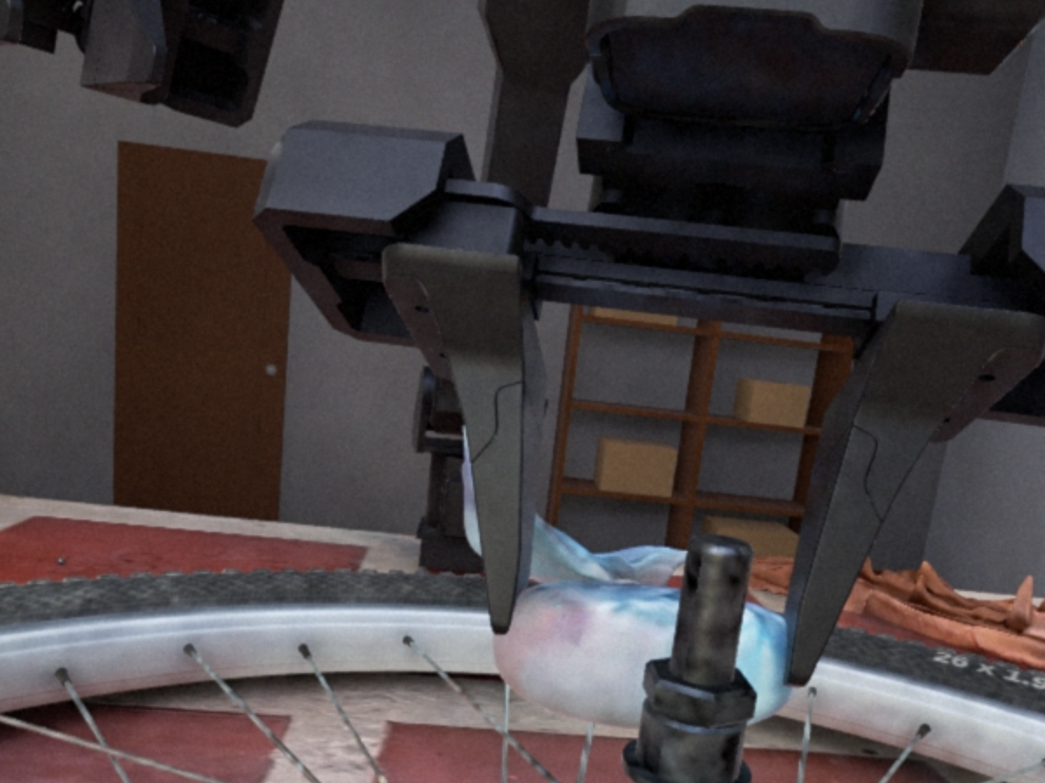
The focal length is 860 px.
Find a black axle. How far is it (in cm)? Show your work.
Position in the image: (709, 694)
Opposite edges: (623, 770), (751, 778)
Span in the image = √((751 − 623)² + (778 − 770)²) = 128 px
Actual span ≈ 1.8 cm
Distance from the camera = focal length × actual span ÷ span in the image = 860 × 1.8 ÷ 128 = 12.1 cm
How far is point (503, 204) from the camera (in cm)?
17.5
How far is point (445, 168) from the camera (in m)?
0.172
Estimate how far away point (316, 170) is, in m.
0.171
